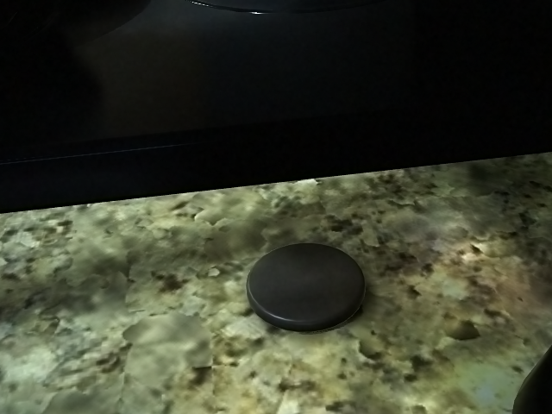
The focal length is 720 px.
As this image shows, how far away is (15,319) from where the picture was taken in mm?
292

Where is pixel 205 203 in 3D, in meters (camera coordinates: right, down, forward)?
(-0.034, -0.002, 0.351)

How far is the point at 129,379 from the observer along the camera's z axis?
0.861 feet

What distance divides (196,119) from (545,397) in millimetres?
314

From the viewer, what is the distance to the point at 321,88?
412mm

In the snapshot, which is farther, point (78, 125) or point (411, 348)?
point (78, 125)

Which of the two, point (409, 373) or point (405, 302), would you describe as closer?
point (409, 373)

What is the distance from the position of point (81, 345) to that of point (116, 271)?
0.144ft

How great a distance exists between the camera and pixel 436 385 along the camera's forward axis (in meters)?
0.252

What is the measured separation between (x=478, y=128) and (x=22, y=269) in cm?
24.6

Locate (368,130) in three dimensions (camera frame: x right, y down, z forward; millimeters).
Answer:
(50, -41, 386)

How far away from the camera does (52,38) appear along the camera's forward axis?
19.61 inches

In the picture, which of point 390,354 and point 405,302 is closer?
point 390,354

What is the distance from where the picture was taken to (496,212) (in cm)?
33.1

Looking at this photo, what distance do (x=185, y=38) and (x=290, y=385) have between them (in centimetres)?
29.7

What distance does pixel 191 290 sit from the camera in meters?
0.300

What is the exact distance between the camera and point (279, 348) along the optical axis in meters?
0.270
